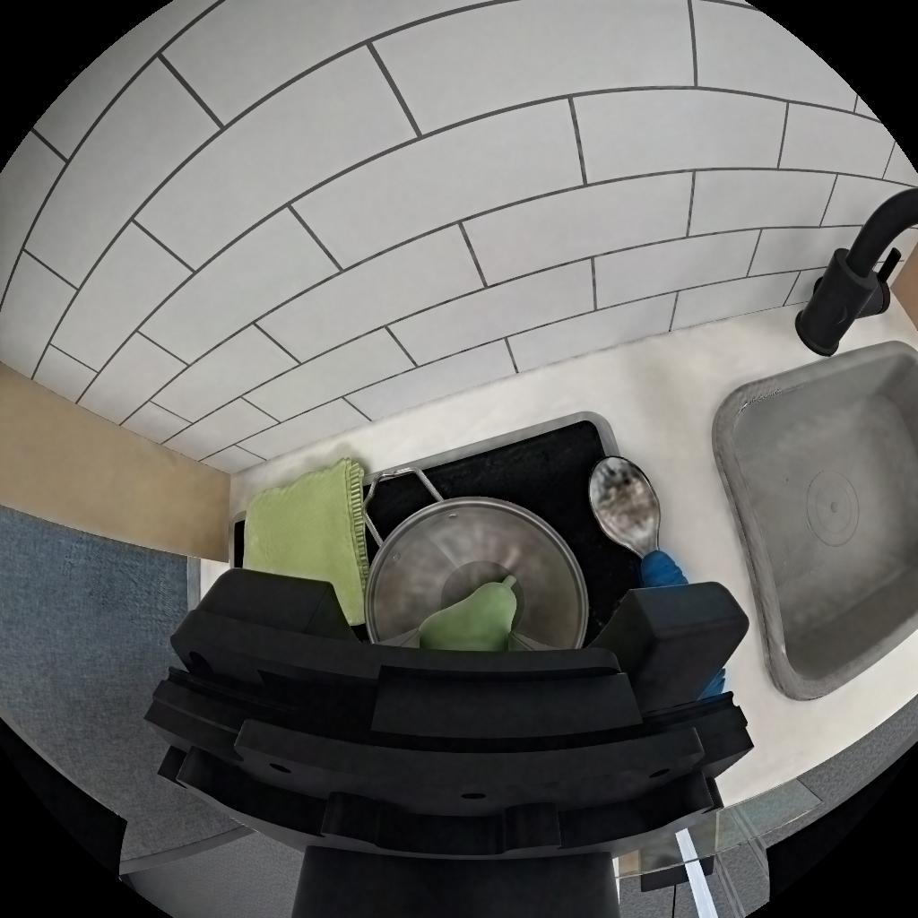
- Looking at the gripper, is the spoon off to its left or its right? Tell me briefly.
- Right!
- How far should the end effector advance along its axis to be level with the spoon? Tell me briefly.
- About 39 millimetres, forward only.
